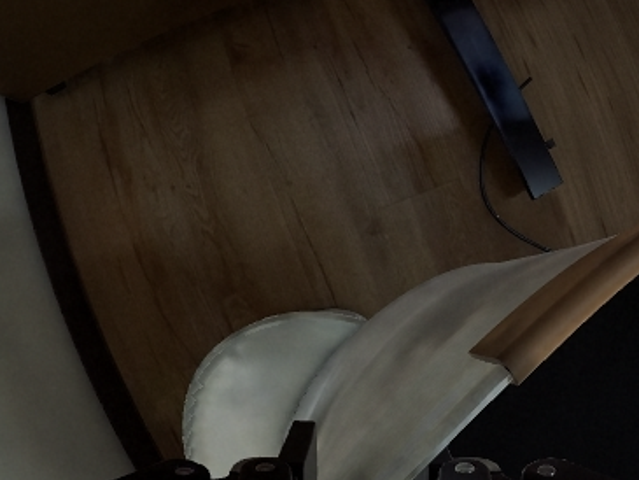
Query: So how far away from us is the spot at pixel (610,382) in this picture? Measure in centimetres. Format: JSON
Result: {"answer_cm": 23.7}
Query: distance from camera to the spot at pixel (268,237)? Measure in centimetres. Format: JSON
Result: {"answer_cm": 88.6}
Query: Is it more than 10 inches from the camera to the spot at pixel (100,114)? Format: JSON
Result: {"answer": true}
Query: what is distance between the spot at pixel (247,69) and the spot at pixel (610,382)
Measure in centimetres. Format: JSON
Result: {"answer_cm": 83.5}
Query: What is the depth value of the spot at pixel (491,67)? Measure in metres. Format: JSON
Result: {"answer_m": 0.784}
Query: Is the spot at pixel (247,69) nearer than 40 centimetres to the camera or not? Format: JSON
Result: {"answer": false}
